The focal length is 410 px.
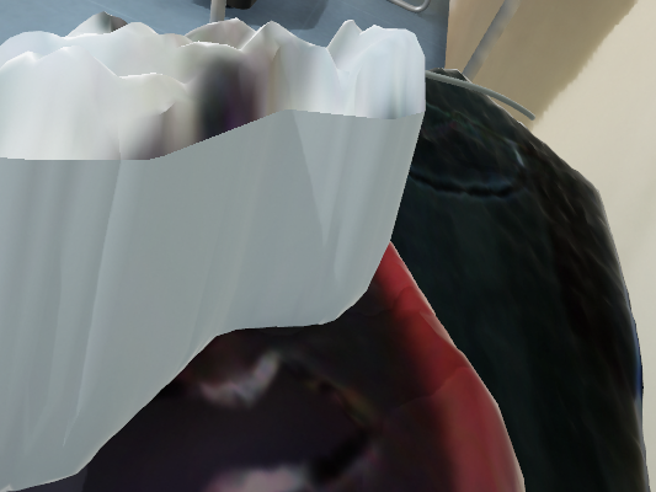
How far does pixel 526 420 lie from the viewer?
25.6 centimetres

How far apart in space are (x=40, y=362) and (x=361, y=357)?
0.300 ft

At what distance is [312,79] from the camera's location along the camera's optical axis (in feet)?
0.30

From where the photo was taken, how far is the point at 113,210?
0.201ft

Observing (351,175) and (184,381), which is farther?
(184,381)

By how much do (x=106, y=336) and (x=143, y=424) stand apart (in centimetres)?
5.5

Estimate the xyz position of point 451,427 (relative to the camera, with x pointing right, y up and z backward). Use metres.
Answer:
(0.036, -0.053, -0.118)

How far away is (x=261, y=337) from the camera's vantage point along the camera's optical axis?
13.6 centimetres

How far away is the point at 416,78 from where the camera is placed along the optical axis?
0.336 feet

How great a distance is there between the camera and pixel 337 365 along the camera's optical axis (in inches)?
5.09

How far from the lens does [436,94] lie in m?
0.37

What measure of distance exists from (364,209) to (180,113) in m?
0.05

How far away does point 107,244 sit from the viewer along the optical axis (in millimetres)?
62

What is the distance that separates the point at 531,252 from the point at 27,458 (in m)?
0.33

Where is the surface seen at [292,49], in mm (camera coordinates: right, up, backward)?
(-8, 44, -91)

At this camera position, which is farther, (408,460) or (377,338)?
(377,338)

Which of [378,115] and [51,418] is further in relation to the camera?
[378,115]
